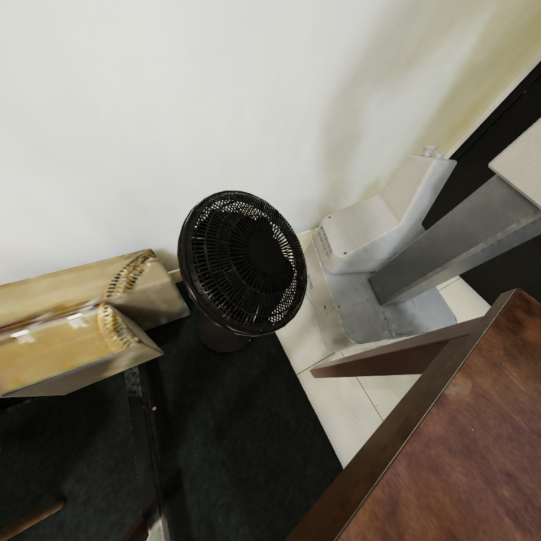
Camera distance of the black mesh-topped cylinder near (239, 254)? A rough figure will do.

~41 cm

hey which is further back, the surface at (414, 120) or the taped carton near (132, 272)

the surface at (414, 120)

Can you measure the black mesh-topped cylinder near (239, 254) to the taped carton near (132, 272)? A rough figure will do.

~39 cm

Which is more close to camera, the surface at (208, 26) or the surface at (114, 370)?

the surface at (208, 26)

From the camera's viewpoint, is the surface at (425, 70) closer in than the surface at (29, 27)?

no

Looking at this photo, what's the depth of the surface at (429, 66)? A rough figure will do.

~61 cm

How far back from the lens is the surface at (502, 112)? A rough figure will do.

~92 cm

Using depth, how far is the surface at (114, 370) from the surface at (429, 66)? A rough figure will do.

~136 cm

